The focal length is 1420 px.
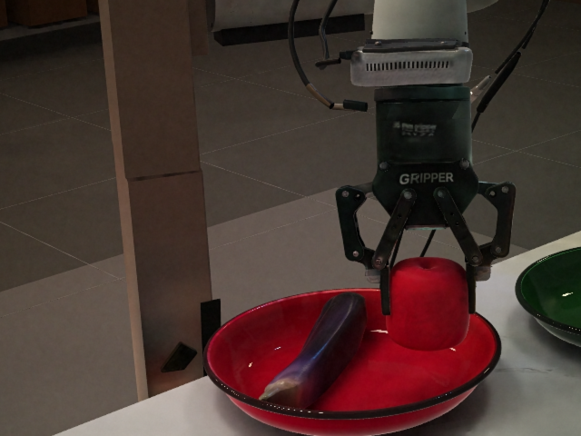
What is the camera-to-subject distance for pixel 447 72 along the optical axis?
1.009m

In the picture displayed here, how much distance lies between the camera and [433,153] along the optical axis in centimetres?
108.2

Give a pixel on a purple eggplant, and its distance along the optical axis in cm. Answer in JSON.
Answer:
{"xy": [315, 356], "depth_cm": 114.8}

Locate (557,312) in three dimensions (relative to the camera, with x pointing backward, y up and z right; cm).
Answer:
(-129.4, -8.7, 24.4)

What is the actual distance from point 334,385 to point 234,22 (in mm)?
438

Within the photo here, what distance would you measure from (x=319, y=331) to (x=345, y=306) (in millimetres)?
39

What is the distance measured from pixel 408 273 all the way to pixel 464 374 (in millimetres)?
125

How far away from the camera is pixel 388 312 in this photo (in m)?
1.119

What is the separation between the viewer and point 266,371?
47.70 inches

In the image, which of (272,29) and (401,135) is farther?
(272,29)

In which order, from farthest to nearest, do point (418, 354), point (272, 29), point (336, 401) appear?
1. point (272, 29)
2. point (418, 354)
3. point (336, 401)

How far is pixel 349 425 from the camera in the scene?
1072 mm

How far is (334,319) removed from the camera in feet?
3.938

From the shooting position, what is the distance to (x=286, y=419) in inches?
42.68

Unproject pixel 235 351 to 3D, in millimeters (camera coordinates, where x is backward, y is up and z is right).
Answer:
(-1218, -115, -47)

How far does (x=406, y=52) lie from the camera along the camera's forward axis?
1013 mm

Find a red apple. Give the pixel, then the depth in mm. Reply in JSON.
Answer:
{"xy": [419, 302], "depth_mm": 1094}

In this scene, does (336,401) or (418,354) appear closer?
(336,401)

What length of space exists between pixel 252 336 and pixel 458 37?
33.0 cm
